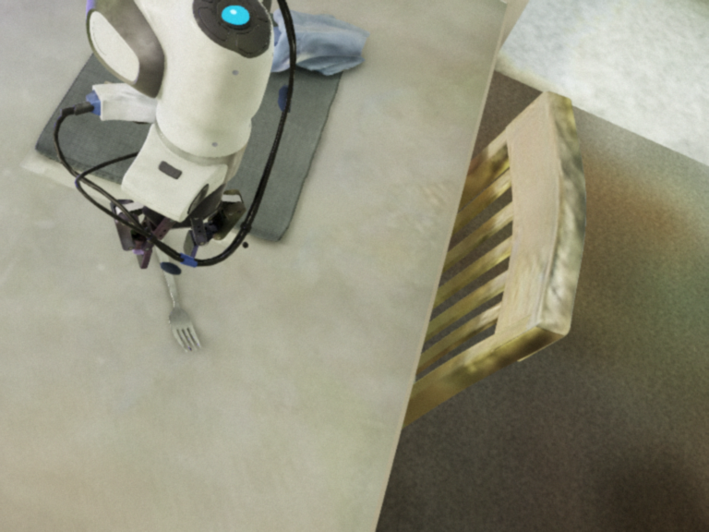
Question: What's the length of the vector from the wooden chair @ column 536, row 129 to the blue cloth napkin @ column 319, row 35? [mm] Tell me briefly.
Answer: 348 mm or so.

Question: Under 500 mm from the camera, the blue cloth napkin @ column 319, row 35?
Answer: Nope

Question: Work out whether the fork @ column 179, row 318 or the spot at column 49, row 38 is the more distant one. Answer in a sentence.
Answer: I think the spot at column 49, row 38.

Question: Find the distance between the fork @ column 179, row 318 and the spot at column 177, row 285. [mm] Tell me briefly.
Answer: Around 46 mm.

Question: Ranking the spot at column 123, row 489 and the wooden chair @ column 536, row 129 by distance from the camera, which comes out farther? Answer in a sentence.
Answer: The wooden chair @ column 536, row 129 is more distant.

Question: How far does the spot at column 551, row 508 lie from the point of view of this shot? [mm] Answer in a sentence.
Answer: The spot at column 551, row 508 sits about 1946 mm away.

